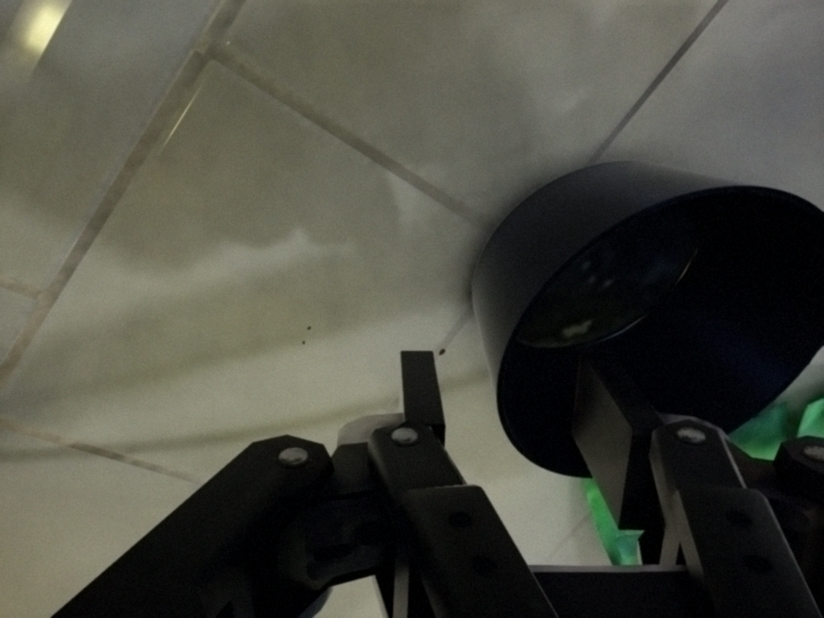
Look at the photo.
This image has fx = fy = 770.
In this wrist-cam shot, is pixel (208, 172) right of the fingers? no
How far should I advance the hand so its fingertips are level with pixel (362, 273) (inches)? I'd say 1.8 inches.
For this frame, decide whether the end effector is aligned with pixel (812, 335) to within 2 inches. no
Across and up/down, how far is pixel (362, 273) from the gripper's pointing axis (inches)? Shift 1.3 inches left and 0.5 inches up.
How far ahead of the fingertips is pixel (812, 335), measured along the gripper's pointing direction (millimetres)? 41 millimetres forward.
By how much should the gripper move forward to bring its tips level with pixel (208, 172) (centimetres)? 2.9 centimetres forward.
